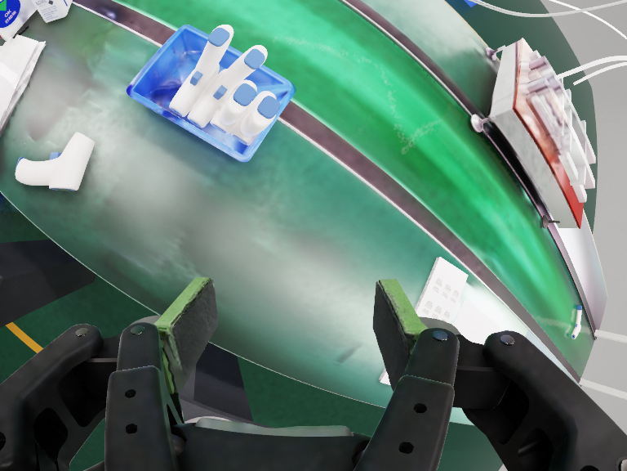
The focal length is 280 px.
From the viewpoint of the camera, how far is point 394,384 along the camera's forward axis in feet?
0.25

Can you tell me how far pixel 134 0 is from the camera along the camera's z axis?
0.34m

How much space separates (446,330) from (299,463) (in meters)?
0.05

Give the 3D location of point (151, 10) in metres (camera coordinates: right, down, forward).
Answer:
(-0.311, -0.432, 0.357)

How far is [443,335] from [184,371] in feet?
0.26

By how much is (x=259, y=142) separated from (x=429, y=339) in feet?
1.11

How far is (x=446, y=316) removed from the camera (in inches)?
21.24

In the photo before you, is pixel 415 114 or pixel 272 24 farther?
pixel 415 114

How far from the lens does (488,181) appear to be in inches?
25.19

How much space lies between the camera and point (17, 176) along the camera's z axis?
25.5 cm

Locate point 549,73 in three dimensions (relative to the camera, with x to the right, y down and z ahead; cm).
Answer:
(65.2, -44.8, 49.6)

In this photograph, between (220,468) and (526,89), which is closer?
(220,468)

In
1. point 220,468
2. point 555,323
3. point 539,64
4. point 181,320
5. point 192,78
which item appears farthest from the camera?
point 555,323

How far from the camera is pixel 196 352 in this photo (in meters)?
0.09

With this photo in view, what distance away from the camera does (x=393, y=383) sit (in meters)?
0.08

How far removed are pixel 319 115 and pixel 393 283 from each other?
44.0 cm

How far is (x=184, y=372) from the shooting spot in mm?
78

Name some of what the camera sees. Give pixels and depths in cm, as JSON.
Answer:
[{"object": "thermometer", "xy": [58, 169], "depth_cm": 27.7}]
